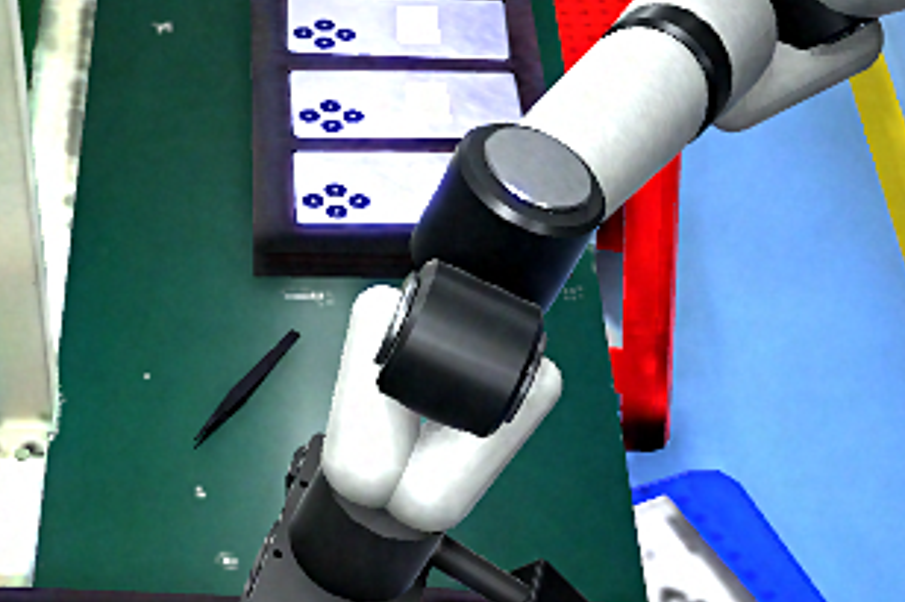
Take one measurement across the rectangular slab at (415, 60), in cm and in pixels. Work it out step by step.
Physical size ≈ 20.5 cm
Opposite edges: (253, 60), (540, 60)
Size in the image = 540 − 253 = 287 px
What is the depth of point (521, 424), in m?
0.81
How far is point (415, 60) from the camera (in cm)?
149.6
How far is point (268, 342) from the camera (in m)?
1.30
